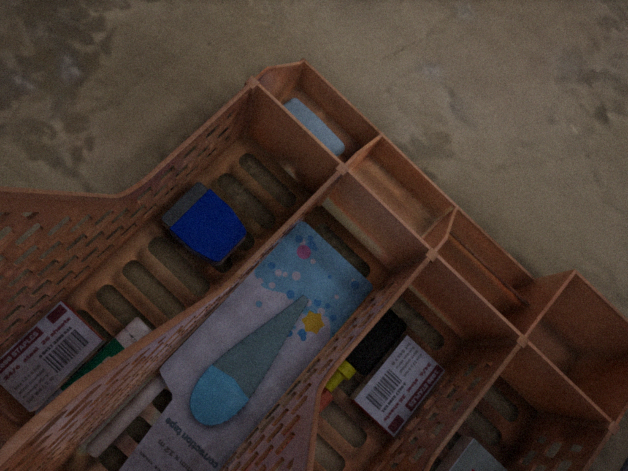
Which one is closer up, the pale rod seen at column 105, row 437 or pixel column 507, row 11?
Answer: The pale rod seen at column 105, row 437.
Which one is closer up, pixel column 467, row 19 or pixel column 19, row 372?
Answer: Pixel column 19, row 372.
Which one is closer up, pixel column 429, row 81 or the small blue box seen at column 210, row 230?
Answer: The small blue box seen at column 210, row 230.
